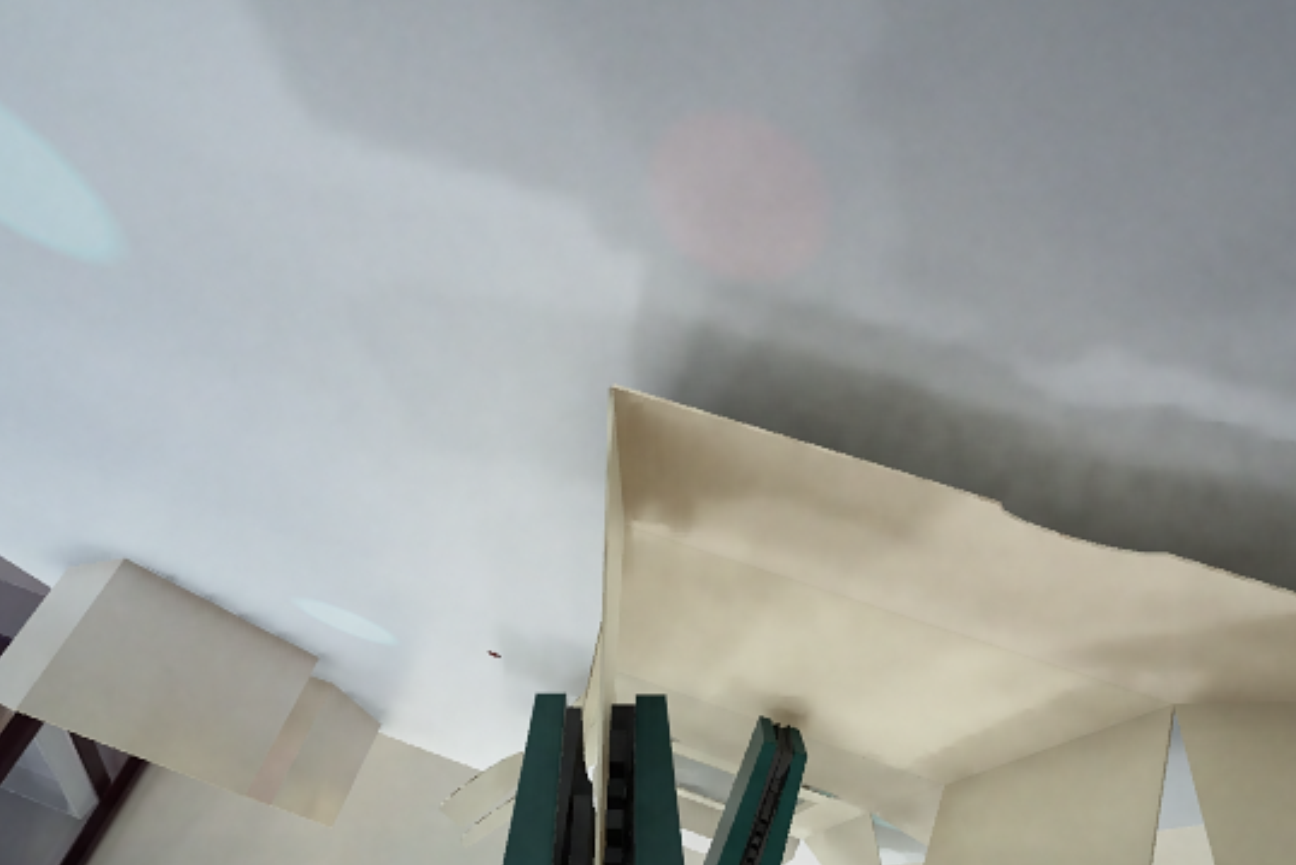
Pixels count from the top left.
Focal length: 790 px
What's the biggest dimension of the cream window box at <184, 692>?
The longest visible dimension of the cream window box at <184, 692> is 156 mm.
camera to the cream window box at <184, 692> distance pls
Measured from the camera, the cream window box at <184, 692> is 419 mm away.
